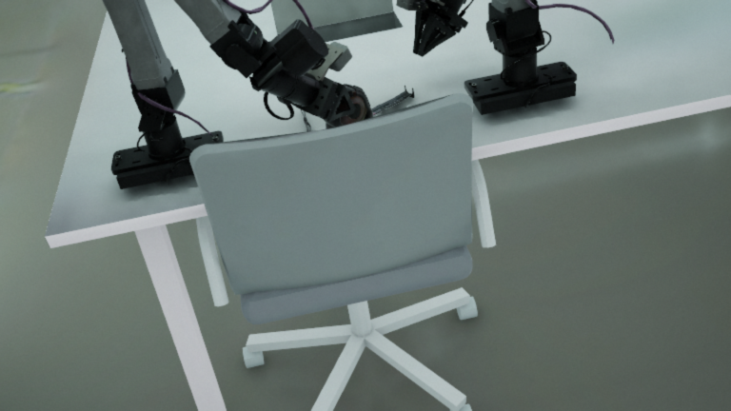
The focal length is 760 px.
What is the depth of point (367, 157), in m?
1.192
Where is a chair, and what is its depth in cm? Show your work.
Position in the image: (326, 250)
Opposite edges: (211, 293), (469, 251)
Size in pixels = sqrt((469 - 211)**2 + (293 - 251)**2) = 261 px
True size ~ 50.3 cm
Depth = focal length * true size / size in pixels = 760 * 50.3 / 261 = 146.5 cm
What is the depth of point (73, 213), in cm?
132.0
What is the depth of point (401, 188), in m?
1.289
